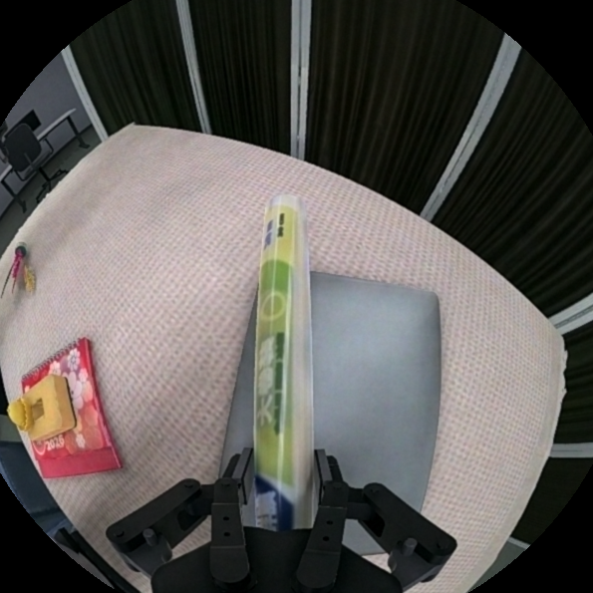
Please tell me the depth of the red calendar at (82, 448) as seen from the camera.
~16 centimeters.
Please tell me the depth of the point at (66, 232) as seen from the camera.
~31 centimeters.
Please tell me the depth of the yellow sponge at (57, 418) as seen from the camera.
~14 centimeters.
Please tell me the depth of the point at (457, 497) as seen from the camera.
~15 centimeters.
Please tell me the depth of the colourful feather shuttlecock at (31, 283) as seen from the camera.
~26 centimeters.
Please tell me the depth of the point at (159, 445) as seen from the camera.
~18 centimeters.
